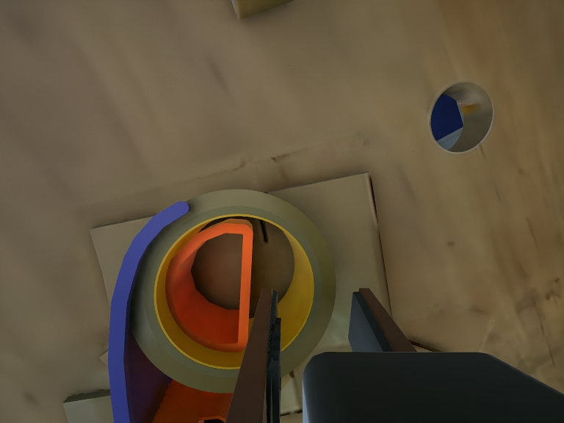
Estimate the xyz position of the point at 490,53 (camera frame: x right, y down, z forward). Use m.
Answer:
(0.154, -0.117, 0.159)

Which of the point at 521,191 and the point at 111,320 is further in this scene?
the point at 521,191

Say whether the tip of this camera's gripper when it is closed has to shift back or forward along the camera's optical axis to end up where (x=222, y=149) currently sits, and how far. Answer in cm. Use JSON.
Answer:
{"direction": "forward", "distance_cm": 6.1}

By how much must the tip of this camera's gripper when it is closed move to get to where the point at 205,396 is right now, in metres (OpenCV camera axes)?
(-0.061, 0.067, 0.036)

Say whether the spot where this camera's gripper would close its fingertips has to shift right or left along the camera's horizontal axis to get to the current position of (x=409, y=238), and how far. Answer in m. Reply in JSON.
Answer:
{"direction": "right", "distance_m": 0.093}

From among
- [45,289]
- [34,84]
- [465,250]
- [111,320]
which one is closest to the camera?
[111,320]

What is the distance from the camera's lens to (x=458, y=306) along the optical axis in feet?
0.650

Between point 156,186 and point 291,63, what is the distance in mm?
129

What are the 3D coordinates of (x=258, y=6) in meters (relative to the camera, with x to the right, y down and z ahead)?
(-0.015, -0.129, 0.136)

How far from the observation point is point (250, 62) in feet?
0.481

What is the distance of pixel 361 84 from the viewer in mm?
155

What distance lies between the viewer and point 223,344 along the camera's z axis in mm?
116

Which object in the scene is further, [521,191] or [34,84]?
[521,191]

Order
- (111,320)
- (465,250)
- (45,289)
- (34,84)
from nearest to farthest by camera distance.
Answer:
(111,320), (34,84), (45,289), (465,250)

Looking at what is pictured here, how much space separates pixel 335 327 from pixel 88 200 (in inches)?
7.90

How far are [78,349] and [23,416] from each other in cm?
8.0

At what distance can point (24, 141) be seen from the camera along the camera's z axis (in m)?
0.143

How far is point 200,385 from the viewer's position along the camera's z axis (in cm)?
10.5

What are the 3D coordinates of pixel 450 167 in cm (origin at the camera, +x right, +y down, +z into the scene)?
(13.5, -3.6, 17.3)

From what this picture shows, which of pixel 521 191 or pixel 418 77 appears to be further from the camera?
pixel 521 191

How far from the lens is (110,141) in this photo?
14.8 cm

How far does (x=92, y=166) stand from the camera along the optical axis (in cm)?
15.0

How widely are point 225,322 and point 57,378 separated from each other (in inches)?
6.58

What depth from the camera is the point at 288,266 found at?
15.6cm

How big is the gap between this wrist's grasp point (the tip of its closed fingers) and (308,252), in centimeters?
2.9

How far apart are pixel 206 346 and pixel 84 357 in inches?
5.60

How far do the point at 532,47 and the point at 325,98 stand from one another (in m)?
0.161
